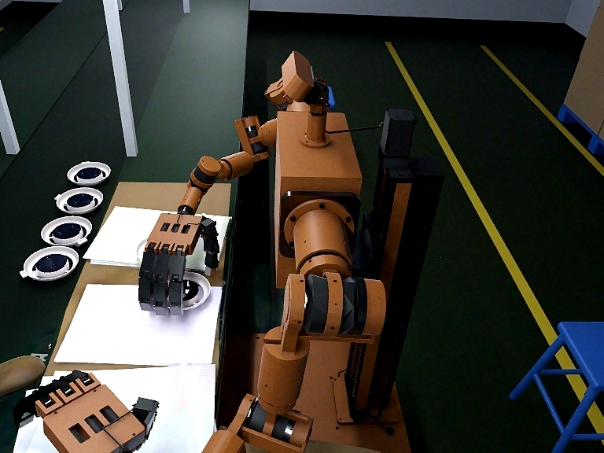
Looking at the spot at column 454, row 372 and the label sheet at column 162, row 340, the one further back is the spot at column 454, row 372.
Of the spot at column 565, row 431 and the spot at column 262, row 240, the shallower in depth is the spot at column 565, row 431.
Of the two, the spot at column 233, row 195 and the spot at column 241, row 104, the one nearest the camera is the spot at column 233, row 195.
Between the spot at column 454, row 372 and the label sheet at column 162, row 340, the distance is 1.34 metres.
